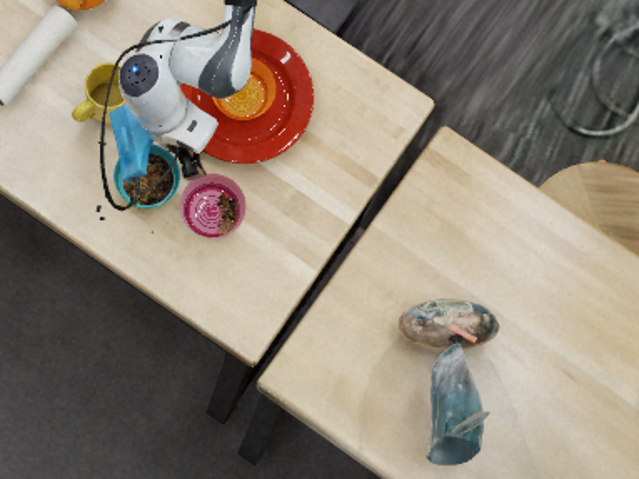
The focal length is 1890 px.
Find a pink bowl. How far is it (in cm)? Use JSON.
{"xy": [206, 191], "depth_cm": 340.4}
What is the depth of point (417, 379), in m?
3.329
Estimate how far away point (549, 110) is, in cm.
448.1
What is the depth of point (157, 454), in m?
4.227
